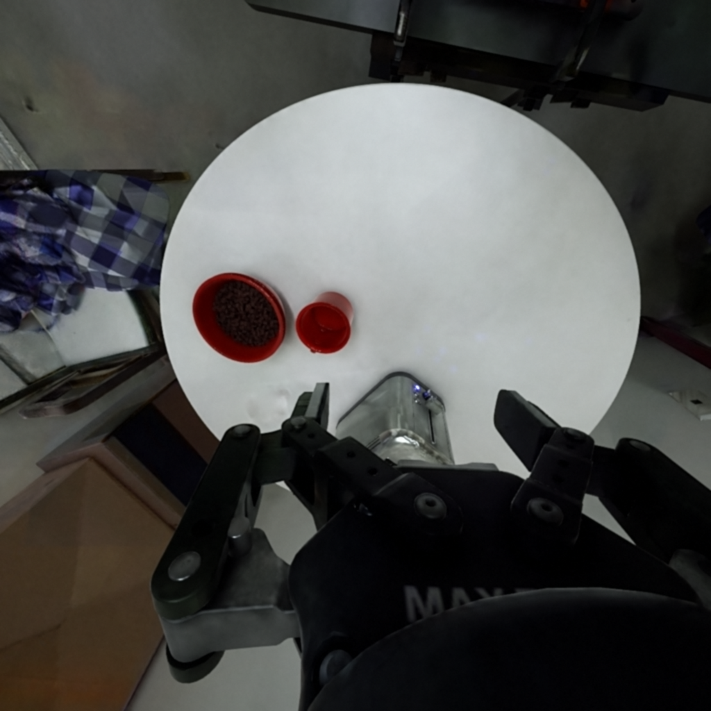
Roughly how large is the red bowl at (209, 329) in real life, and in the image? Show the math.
Actual span ≈ 16.3 cm
Opposite edges: (202, 283), (273, 354)
Span in the image = √((273 - 202)² + (354 - 283)²) = 100 px
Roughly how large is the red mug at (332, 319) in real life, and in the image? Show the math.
Actual span ≈ 11.1 cm
Opposite edges: (304, 344), (351, 304)
Span in the image = √((351 - 304)² + (344 - 304)²) = 62 px
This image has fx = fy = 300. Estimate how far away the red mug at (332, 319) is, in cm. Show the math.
Distance from the camera = focal length × actual span / span in the image = 300 × 11.1 / 62 = 53.7 cm
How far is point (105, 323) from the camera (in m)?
0.86
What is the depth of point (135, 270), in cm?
76.7
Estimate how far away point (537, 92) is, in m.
0.42
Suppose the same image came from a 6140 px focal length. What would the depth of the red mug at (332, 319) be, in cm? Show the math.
Distance from the camera = focal length × actual span / span in the image = 6140 × 11.1 / 62 = 1099.3 cm
